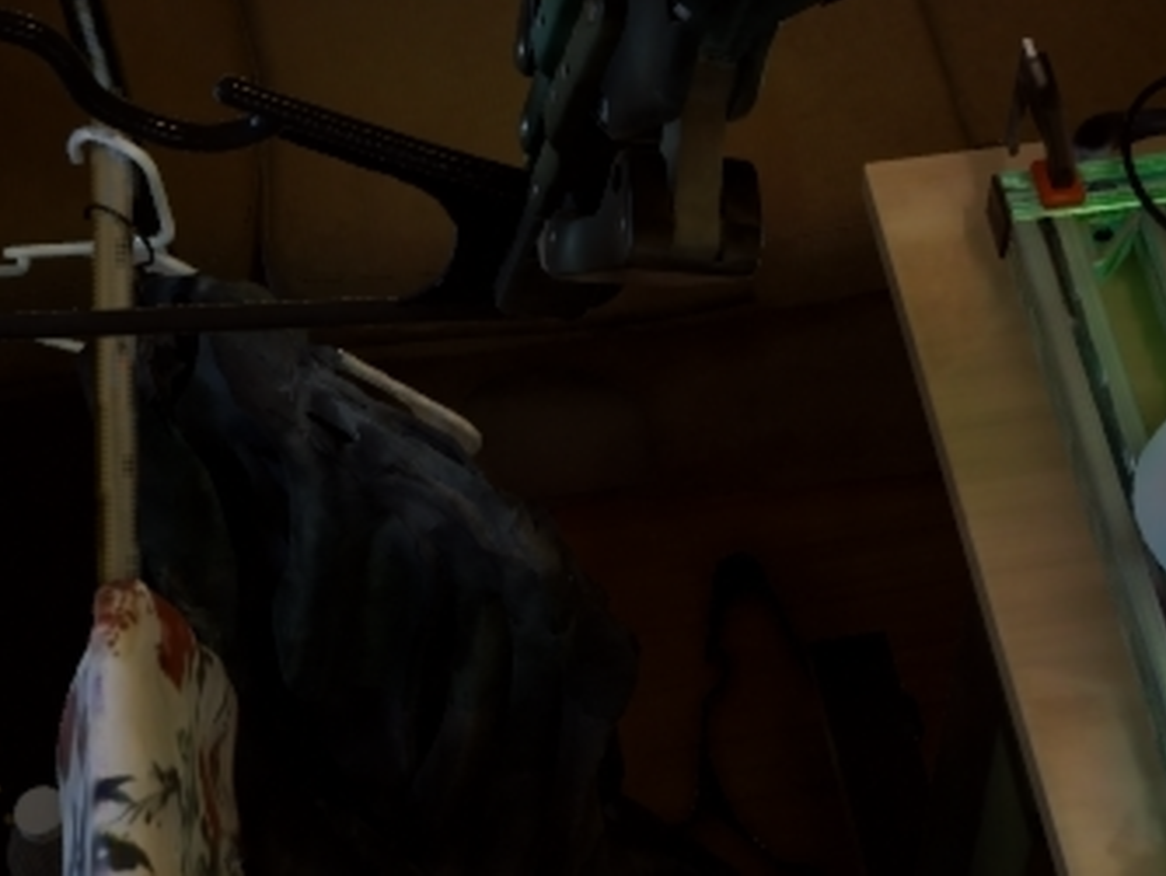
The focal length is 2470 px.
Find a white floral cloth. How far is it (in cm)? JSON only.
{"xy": [179, 818], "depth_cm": 117.8}
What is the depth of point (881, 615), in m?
2.155
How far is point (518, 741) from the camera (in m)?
1.485
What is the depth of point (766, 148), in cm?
190.6
